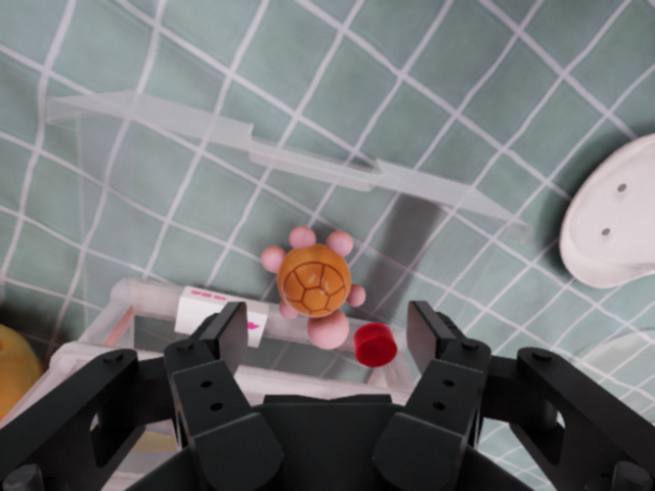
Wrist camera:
The range from the camera to the point at (493, 37) is 17.7 cm.
The point at (339, 389) lies at roughly 19.4 cm from the camera.
In this image, the depth of the turtle toy at (299, 271) is roughly 19.6 cm.
